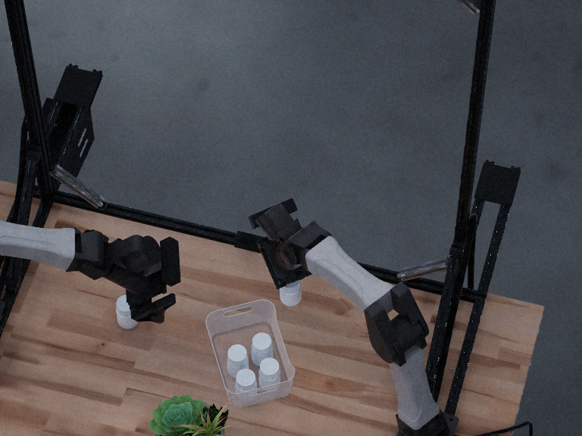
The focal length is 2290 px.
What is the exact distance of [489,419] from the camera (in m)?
4.508

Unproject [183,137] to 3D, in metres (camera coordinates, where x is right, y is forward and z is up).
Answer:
(-0.270, 5.744, 0.202)

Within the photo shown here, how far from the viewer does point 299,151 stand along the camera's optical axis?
18.772 ft

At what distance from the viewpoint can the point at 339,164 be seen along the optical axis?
5700 mm

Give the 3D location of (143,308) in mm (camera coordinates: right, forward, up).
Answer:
(-282, 4396, -174)

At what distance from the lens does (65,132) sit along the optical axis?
4.869 metres

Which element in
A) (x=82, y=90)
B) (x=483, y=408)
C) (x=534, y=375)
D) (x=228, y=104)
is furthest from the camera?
(x=228, y=104)

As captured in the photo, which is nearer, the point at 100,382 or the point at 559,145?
the point at 100,382

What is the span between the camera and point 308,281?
183.88 inches

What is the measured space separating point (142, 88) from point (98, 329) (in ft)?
4.356

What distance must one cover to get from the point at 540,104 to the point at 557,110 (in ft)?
0.147

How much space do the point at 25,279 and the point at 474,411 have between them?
0.952m

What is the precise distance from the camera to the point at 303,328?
4614mm

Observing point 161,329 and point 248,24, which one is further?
point 248,24

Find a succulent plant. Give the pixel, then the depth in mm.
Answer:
(198,416), 4354 mm

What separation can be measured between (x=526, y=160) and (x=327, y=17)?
2.157 feet

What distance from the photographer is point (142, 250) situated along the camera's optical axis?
14.010 feet

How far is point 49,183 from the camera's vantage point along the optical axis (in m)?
4.701
